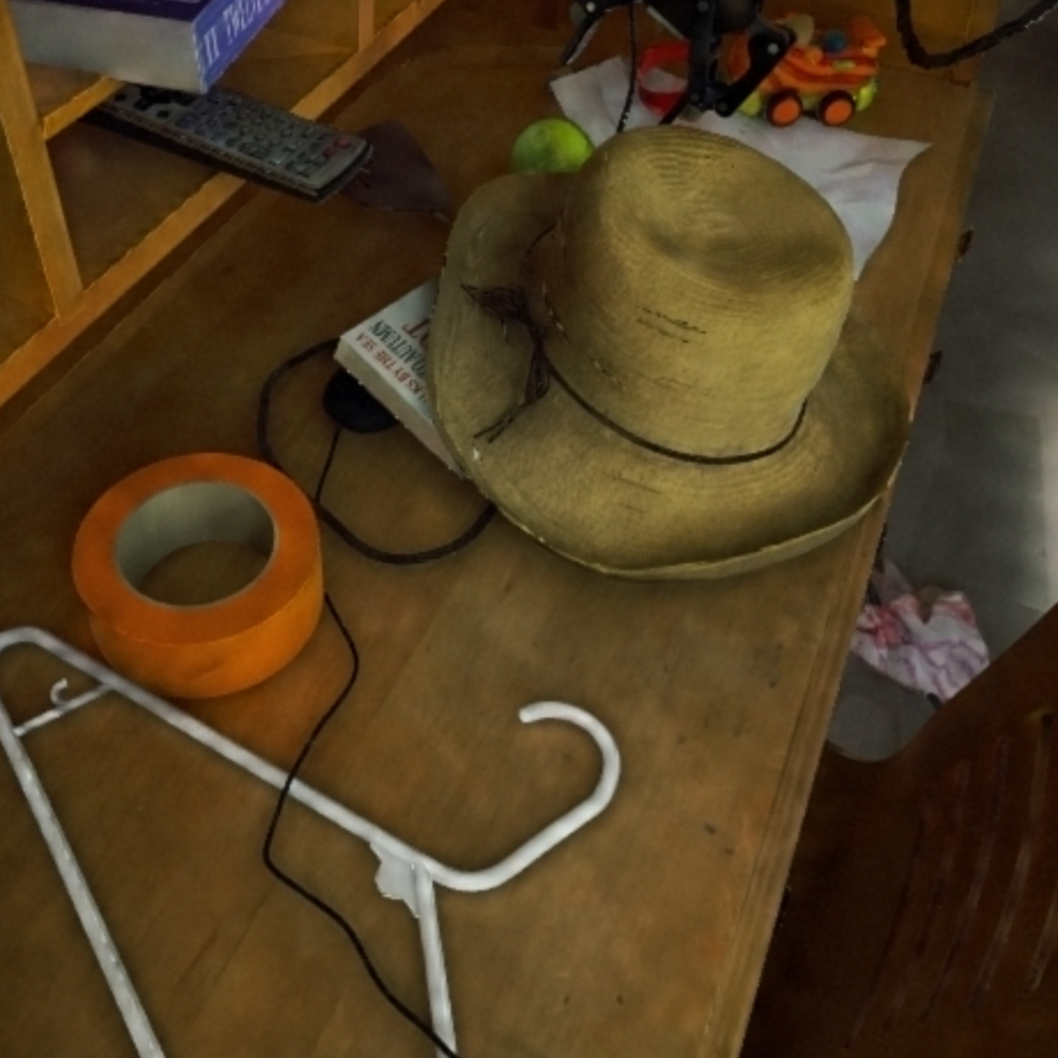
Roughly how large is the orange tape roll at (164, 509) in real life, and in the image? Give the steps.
True span ≈ 11.5 cm
Edge pixels: (86, 614), (319, 536)
Span in the image = √((319 − 86)² + (614 − 536)²) = 246 px
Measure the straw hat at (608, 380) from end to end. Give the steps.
True span ≈ 22.1 cm
Edge pixels: (444, 441), (852, 291)
Span in the image = √((852 − 444)² + (441 − 291)²) = 435 px
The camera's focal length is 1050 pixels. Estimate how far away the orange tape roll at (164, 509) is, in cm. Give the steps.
Distance from the camera = focal length × true span / span in the image = 1050 × 11.5 / 246 = 49.1 cm
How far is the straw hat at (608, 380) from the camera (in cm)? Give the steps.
Distance from the camera = focal length × true span / span in the image = 1050 × 22.1 / 435 = 53.3 cm
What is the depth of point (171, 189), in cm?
52.1
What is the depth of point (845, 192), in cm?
79.9
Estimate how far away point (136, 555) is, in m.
0.544
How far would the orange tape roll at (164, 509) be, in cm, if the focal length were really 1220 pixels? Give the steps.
Distance from the camera = focal length × true span / span in the image = 1220 × 11.5 / 246 = 57.0 cm
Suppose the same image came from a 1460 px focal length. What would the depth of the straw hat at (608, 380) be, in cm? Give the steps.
Distance from the camera = focal length × true span / span in the image = 1460 × 22.1 / 435 = 74.2 cm
